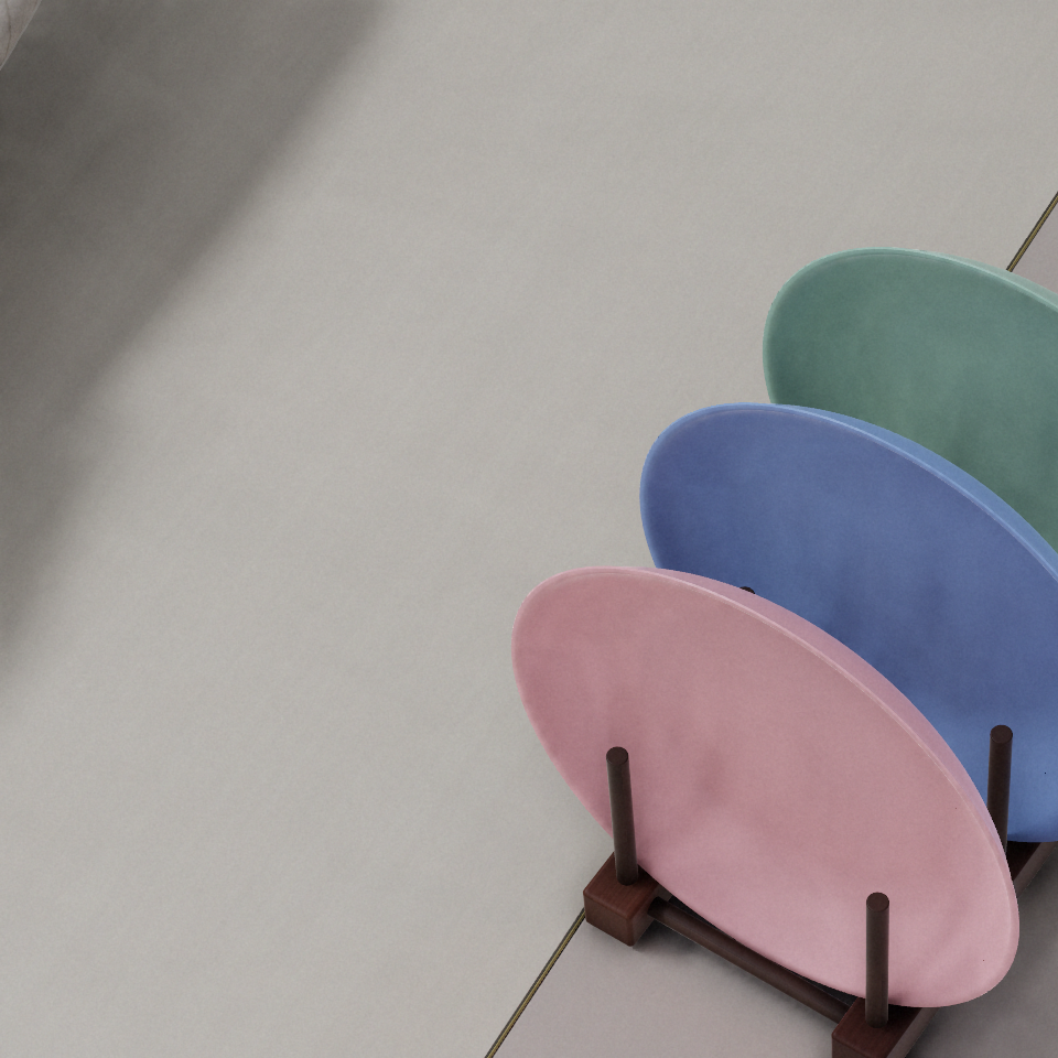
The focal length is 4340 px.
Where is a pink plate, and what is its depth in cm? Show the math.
Location: (633, 660)
Edges: (533, 589), (1009, 969)
Size in the image = √((1009 − 533)² + (969 − 589)²) = 609 px
Physical size ≈ 19.8 cm
Depth = focal length × physical size ÷ size in the image = 4340 × 19.8 ÷ 609 = 141.1 cm
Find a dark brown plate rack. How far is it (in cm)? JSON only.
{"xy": [881, 1023], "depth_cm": 146.1}
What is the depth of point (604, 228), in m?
1.69
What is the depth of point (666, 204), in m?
1.70
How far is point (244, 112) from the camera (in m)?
1.73
